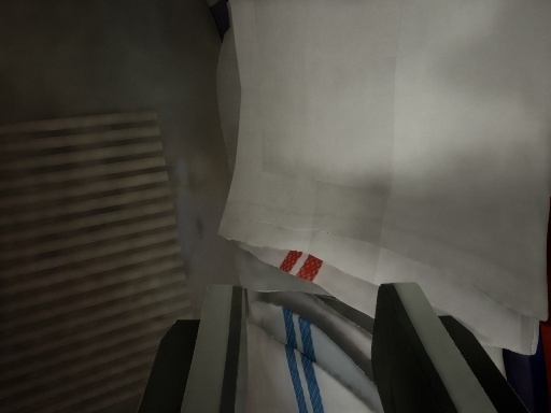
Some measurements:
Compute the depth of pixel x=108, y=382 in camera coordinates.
Maybe 310mm.
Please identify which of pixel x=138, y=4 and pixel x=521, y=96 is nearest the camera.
pixel x=521, y=96
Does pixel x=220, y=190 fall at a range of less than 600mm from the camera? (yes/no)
yes
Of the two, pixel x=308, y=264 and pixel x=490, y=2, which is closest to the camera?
Pixel x=490, y=2, I think.
